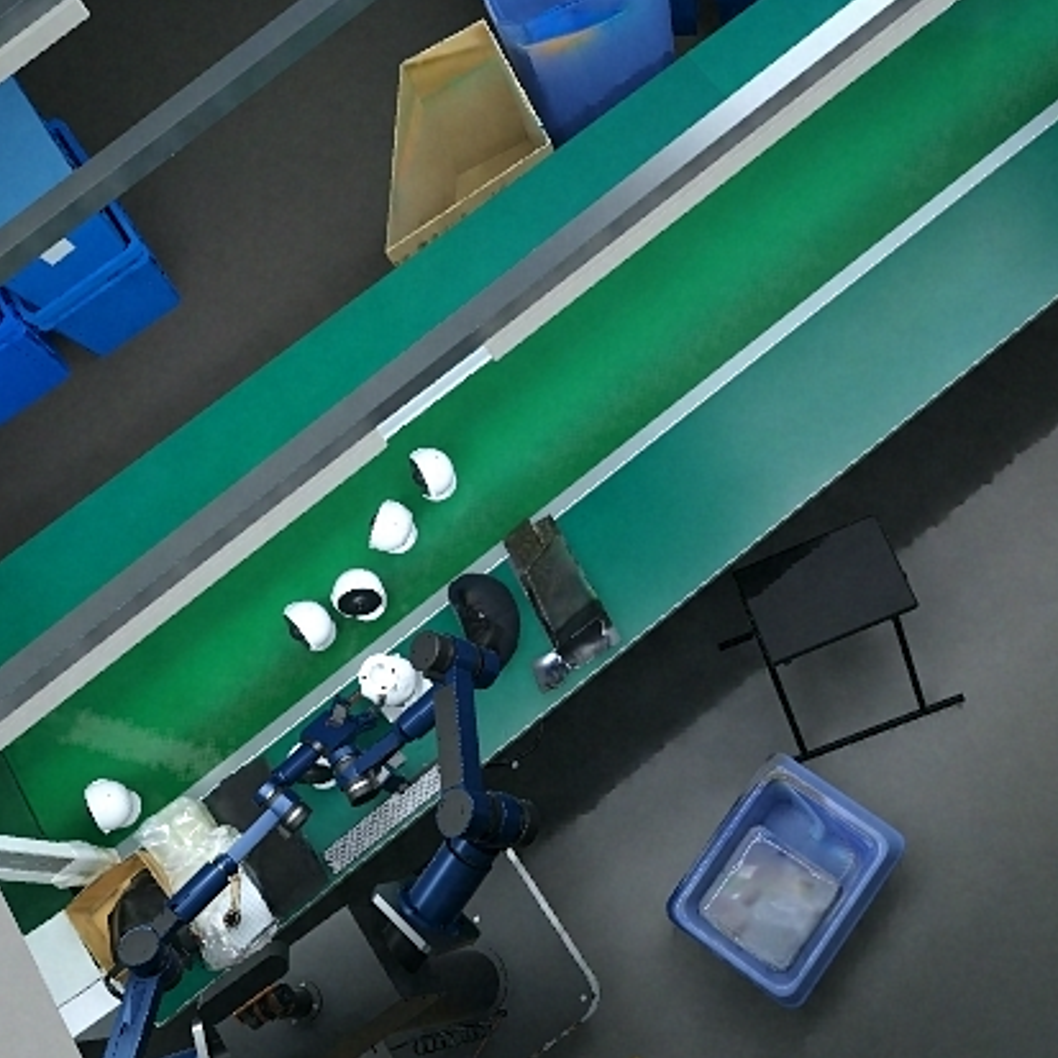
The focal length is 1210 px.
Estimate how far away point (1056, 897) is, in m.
3.09
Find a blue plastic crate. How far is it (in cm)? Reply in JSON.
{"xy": [764, 913], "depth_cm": 302.5}
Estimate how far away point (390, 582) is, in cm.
279.5
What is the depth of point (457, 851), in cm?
204.0
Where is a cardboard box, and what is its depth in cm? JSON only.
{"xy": [106, 892], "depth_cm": 268.1}
